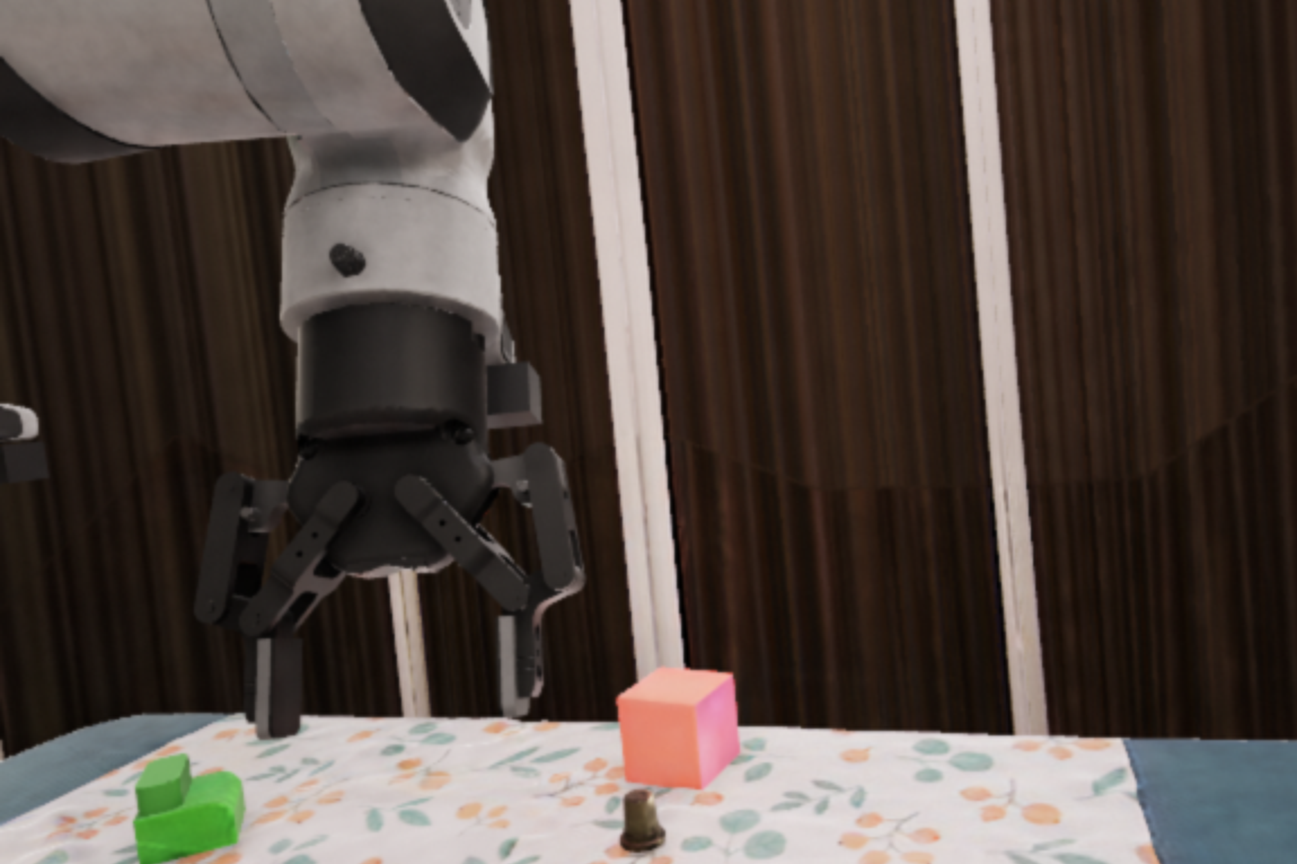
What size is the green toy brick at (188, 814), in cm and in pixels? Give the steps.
Real size ≈ 7.9 cm
Edges: (174, 755), (198, 853)
Apparent size = √((198 - 174)² + (853 - 755)²) = 101 px
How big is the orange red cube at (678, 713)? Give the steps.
Real size ≈ 9.8 cm
Edges: (678, 667), (678, 787)
Apparent size = 787 - 667 = 120 px
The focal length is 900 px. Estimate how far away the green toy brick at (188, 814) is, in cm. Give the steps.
Distance from the camera = focal length · real size / apparent size = 900 · 7.9 / 101 = 70.4 cm
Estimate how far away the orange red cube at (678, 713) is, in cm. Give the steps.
Distance from the camera = focal length · real size / apparent size = 900 · 9.8 / 120 = 73.5 cm
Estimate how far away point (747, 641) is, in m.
1.04
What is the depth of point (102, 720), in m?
1.02
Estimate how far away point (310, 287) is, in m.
0.35
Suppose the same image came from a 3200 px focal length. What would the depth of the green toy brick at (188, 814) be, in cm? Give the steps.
Distance from the camera = focal length · real size / apparent size = 3200 · 7.9 / 101 = 250.3 cm
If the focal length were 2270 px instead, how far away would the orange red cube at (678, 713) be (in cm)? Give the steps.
Distance from the camera = focal length · real size / apparent size = 2270 · 9.8 / 120 = 185.4 cm
